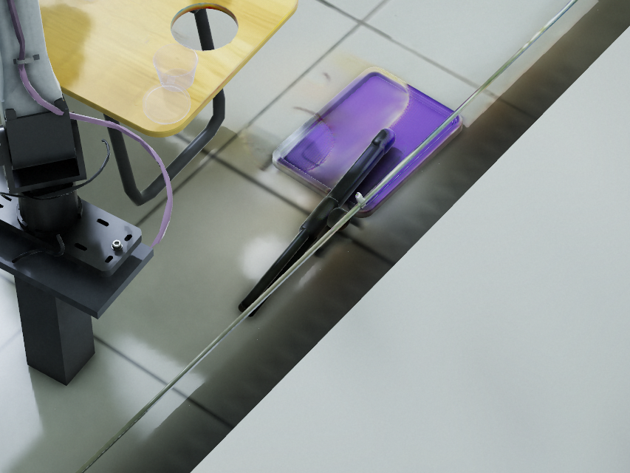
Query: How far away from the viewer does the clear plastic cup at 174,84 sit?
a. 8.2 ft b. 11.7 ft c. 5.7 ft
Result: a.
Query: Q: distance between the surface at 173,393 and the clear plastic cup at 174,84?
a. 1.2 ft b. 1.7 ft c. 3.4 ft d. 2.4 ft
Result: a.
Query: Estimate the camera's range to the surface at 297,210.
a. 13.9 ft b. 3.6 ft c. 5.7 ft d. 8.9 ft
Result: d.
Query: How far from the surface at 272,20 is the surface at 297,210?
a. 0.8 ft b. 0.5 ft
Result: a.
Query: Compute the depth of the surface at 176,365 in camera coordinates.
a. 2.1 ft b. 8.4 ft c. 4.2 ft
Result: b.
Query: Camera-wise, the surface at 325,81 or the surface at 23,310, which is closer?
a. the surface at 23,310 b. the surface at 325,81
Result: a.
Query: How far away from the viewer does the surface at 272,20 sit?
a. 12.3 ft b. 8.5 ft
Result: b.
